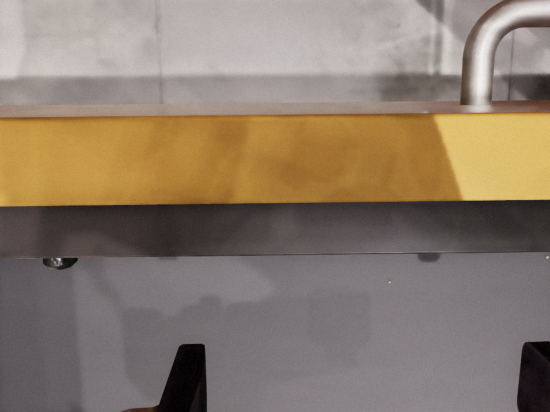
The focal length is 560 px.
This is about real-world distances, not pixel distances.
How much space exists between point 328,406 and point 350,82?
815mm

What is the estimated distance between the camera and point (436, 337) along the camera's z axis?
0.682 ft

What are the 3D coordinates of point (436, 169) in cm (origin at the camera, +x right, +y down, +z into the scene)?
(3.5, -0.8, 11.9)

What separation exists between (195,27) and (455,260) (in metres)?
0.832

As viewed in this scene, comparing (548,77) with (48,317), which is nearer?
(48,317)

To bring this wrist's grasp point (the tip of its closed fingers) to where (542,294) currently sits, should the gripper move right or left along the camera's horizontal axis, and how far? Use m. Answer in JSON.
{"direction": "right", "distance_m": 0.075}

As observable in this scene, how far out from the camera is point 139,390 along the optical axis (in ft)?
0.688

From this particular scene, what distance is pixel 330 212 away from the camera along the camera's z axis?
14.6cm

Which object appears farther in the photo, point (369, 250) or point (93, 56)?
point (93, 56)

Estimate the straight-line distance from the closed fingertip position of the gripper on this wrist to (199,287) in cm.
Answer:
6.6

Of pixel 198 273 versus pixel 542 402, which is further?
pixel 198 273

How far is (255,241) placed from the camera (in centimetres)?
14.7

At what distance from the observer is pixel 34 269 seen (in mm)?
200

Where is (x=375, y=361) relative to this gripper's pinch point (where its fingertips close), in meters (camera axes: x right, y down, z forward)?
(0.014, 0.015, 0.046)

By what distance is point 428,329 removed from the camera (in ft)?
0.680

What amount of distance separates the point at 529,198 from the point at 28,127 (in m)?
0.108

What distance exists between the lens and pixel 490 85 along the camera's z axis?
0.553 ft

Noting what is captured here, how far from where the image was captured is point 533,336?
0.209 m

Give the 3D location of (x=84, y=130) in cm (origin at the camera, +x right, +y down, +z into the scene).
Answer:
(-4.0, -1.6, 11.6)

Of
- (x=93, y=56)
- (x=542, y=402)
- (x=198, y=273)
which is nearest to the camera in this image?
(x=542, y=402)

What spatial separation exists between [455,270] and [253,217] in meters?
0.094

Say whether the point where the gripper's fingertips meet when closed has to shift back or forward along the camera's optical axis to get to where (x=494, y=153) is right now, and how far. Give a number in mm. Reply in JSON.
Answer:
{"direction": "back", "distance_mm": 45}

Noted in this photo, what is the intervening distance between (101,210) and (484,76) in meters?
0.117

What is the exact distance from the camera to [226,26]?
0.943 m

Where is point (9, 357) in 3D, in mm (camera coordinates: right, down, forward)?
(-98, 56, 206)

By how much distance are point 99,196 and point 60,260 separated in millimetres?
43

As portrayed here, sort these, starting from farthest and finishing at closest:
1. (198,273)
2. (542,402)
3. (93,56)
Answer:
1. (93,56)
2. (198,273)
3. (542,402)
